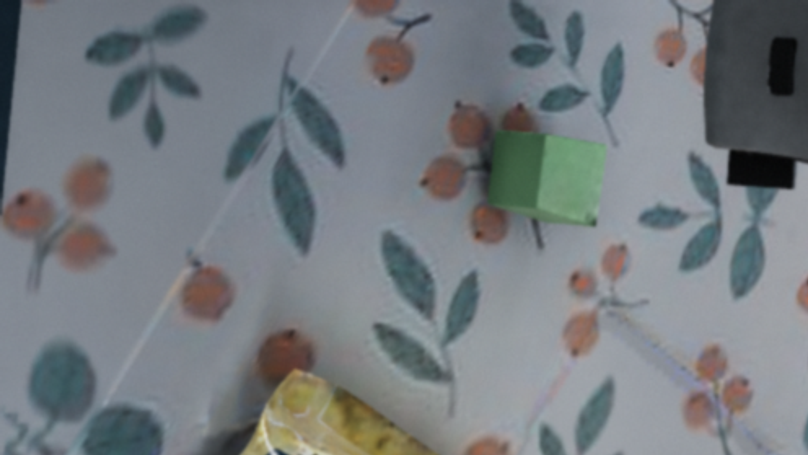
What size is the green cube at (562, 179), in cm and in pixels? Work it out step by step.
True size ≈ 5.1 cm
Edge pixels: (492, 171), (602, 185)
Size in the image = √((602 − 492)² + (185 − 171)²) = 111 px
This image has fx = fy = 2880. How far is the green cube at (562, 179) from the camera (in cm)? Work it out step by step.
Depth = focal length × true size / size in the image = 2880 × 5.1 / 111 = 132.3 cm
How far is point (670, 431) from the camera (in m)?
1.398
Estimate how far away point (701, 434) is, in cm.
141.1
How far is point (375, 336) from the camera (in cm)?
128.0
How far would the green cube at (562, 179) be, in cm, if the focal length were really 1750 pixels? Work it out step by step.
Depth = focal length × true size / size in the image = 1750 × 5.1 / 111 = 80.4 cm
